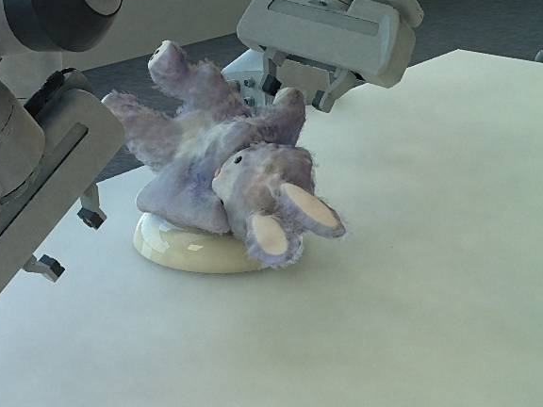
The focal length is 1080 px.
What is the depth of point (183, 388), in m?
0.872
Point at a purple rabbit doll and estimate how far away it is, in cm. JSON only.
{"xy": [230, 189], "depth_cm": 104.8}
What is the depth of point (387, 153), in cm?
144.7
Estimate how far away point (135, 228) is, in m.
1.186
